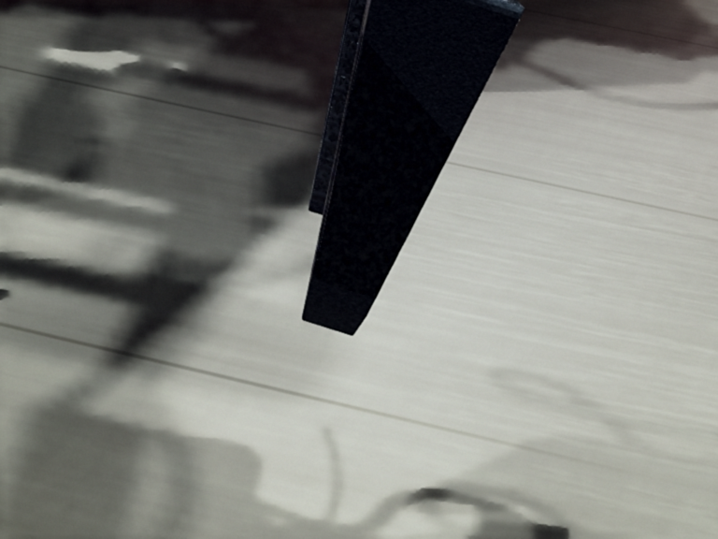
### Determine the distance from the surface at (97,115) to the surface at (122,83). Tell me briefly.
About 0.036m.

### Tell me how far it is between the surface at (158,191) and the surface at (112,123). Tell me briefly.
Around 0.061m, point to point.

### Next: the surface at (172,237) or the surface at (386,54), which is closer to the camera? Tell me briefly.
The surface at (386,54) is closer to the camera.

### Estimate the camera's range to the surface at (158,191). Tell me briefly.
0.758m, roughly.

### Compute the depth of the surface at (112,123) in camera coordinates. Tell me briefly.
Roughly 0.810m.

### Depth to the surface at (97,115), please. Tell me briefly.
Its depth is about 0.815m.

